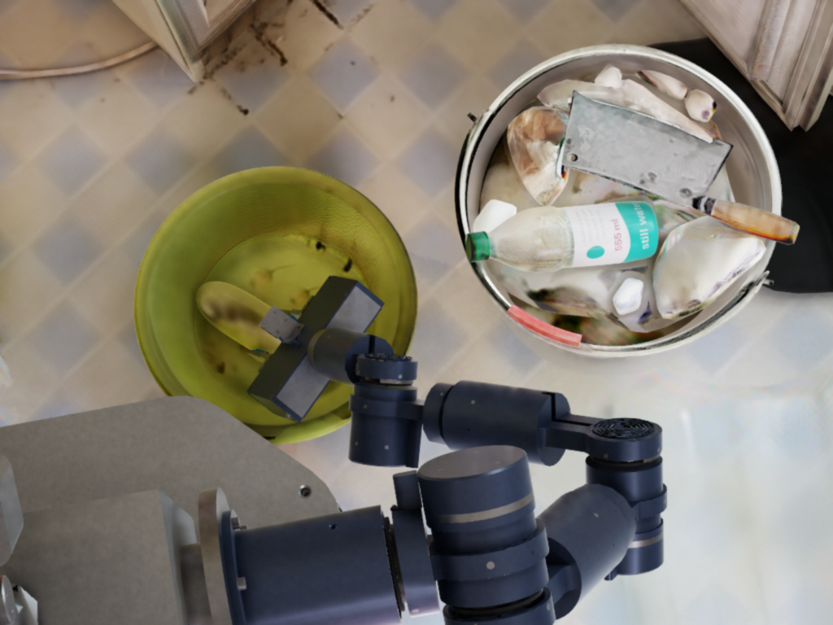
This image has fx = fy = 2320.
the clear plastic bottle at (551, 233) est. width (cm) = 6
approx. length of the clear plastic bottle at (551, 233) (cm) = 17
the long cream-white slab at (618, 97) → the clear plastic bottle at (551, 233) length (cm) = 18
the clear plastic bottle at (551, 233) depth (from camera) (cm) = 235
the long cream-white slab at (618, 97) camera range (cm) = 242
